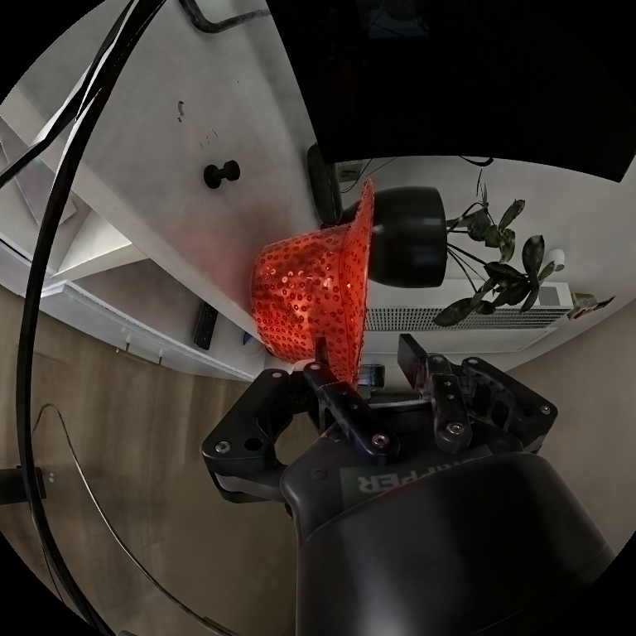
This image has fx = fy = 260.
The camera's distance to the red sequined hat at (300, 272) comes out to 7.6 inches.
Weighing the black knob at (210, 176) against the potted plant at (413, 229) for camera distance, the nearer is the black knob.
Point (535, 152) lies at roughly 9.7 inches from the camera.
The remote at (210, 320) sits 17.6 inches from the camera.
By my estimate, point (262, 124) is 9.4 inches from the camera.
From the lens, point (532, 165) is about 17.8 inches away.
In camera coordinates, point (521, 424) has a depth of 2.9 inches.
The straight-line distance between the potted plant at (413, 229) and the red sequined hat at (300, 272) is 12.5 inches.
